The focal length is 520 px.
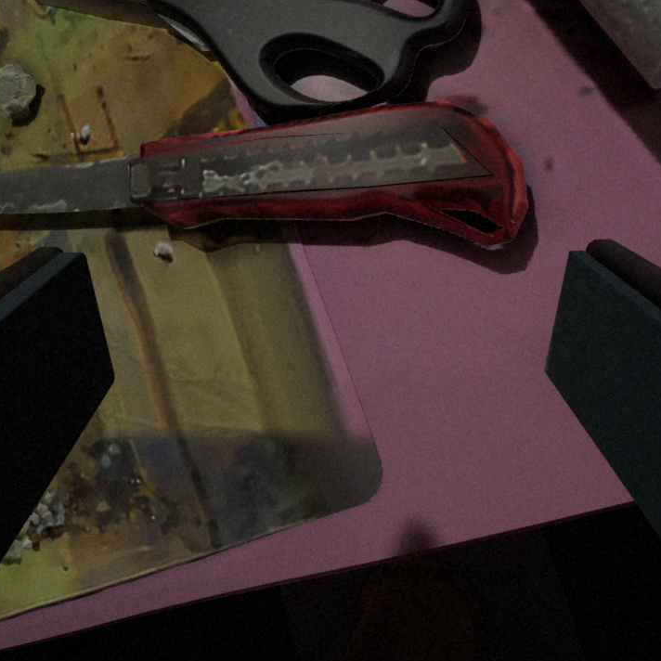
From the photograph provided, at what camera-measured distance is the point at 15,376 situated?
5.6 centimetres

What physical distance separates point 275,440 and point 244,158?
0.322ft

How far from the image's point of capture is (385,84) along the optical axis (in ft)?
0.543

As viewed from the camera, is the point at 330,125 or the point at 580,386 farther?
the point at 330,125

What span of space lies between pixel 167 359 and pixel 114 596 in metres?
0.096

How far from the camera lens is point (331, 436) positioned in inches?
7.16

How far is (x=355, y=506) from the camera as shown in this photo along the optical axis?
0.587ft

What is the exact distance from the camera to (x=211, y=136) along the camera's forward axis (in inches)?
7.01

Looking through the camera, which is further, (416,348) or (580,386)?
(416,348)

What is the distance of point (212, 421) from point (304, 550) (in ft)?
0.187

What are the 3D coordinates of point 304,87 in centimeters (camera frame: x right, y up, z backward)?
(-0.9, 8.8, -18.8)

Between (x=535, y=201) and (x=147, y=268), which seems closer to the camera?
(x=535, y=201)

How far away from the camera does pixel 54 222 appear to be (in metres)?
0.218

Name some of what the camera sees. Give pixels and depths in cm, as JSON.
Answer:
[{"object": "red utility knife", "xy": [336, 165], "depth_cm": 16.4}]

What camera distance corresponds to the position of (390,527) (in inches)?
6.94

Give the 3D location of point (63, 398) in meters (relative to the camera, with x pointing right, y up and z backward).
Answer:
(-0.034, -0.009, -0.067)

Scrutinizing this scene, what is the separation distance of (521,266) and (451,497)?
0.078m

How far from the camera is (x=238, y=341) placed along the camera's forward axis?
19.3cm
